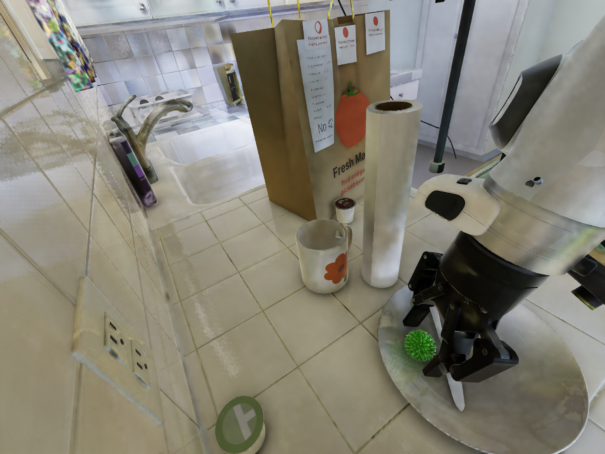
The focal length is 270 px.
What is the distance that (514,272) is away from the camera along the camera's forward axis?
213 millimetres

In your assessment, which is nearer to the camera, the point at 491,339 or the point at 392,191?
the point at 491,339

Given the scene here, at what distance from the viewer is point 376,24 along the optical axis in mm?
532

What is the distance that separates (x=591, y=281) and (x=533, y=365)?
0.523 feet

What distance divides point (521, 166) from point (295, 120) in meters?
0.378

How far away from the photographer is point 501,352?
0.747ft

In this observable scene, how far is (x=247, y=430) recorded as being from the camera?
0.274 m

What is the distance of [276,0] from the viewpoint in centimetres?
158.1

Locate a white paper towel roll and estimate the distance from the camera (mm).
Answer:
[397, 159], 308 mm

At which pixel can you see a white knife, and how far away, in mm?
[458, 394], 300 mm

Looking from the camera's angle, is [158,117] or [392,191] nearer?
[392,191]

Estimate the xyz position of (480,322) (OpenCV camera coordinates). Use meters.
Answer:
(0.164, 0.088, 0.244)

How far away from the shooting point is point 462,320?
0.862 feet

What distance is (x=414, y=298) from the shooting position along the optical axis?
340 mm

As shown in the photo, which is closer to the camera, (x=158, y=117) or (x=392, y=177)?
(x=392, y=177)

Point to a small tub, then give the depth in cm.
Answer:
(238, 418), 28.3 cm

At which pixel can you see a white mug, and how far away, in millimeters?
(316, 262), 405 millimeters

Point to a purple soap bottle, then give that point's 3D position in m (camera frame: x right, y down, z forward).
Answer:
[122,145], at (-0.449, -0.202, 0.661)

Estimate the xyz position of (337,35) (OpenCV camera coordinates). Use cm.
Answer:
(6.2, -34.5, 47.7)

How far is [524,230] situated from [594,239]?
4.1 cm

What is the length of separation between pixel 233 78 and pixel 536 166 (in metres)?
1.856

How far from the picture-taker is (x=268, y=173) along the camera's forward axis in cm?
65.6
